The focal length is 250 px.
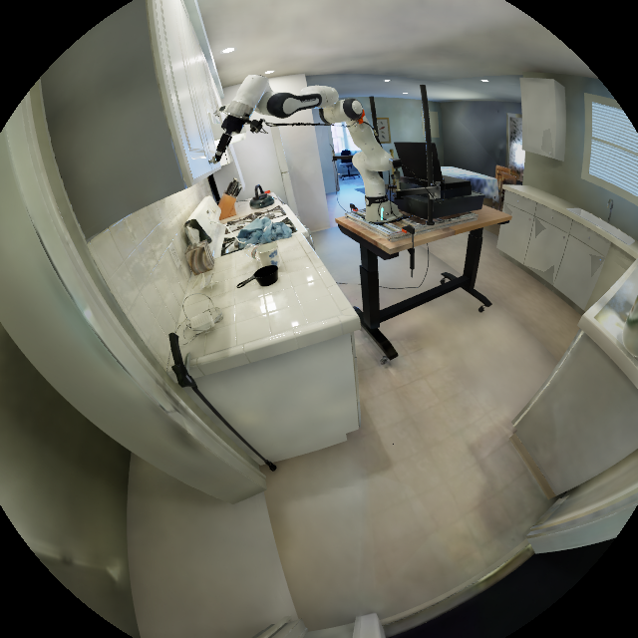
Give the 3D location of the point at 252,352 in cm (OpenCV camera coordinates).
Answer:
(-19.0, 9.6, 70.8)

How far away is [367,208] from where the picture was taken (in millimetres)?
1287

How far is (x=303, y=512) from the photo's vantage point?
40.89 inches

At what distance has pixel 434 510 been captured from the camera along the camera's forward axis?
92.5 centimetres

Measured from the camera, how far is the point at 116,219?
40.7 centimetres

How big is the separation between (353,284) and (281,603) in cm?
257.2

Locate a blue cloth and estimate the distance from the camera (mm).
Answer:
(251, 229), 1282 mm

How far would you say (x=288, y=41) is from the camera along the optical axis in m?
1.222

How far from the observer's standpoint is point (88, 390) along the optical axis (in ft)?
1.406

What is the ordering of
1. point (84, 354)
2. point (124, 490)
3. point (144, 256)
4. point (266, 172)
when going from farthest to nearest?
point (266, 172), point (124, 490), point (144, 256), point (84, 354)

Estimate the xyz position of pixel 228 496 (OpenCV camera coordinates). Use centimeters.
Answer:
(-45.8, 90.4, 101.6)

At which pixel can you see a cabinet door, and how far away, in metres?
(190, 131), 0.455 metres

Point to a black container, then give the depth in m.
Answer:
(263,279), 0.924 m

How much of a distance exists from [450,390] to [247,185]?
2.629 meters

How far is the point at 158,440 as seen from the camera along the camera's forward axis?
617 mm

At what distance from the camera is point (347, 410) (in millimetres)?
1105

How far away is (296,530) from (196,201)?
2168mm

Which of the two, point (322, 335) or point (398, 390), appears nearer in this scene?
point (322, 335)

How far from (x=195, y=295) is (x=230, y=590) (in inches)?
59.05

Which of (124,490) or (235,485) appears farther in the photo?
(124,490)
